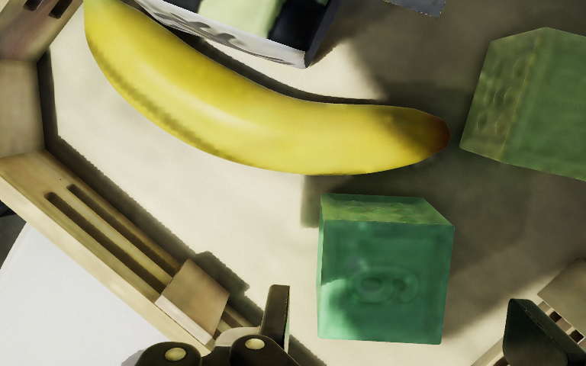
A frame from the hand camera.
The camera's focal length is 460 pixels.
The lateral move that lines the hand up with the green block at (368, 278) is 0.004 metres to the left.
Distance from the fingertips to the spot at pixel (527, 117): 0.091 metres.
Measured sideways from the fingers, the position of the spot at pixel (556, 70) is 0.065 metres to the right.
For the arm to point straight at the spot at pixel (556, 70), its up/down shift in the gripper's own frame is 0.084 metres up.
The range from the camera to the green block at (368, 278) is 0.197 metres.
